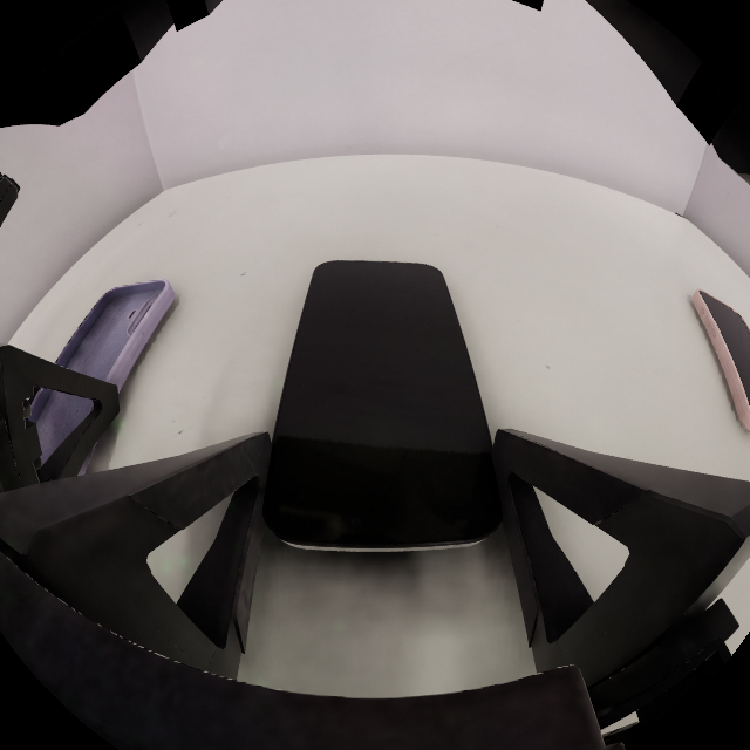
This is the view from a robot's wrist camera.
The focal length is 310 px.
What's the camera depth reading for the pink phone case at (x=706, y=319)?
(1) 147 mm
(2) 378 mm
(3) 608 mm
(4) 236 mm
=> 1
What gripper opening do I need for the black phone at (x=399, y=440)?
(1) 39 mm
(2) 71 mm
=> 2
camera to the purple phone case at (x=114, y=335) distance pls
(1) 150 mm
(2) 54 mm
(3) 91 mm
(4) 33 mm
=> 1
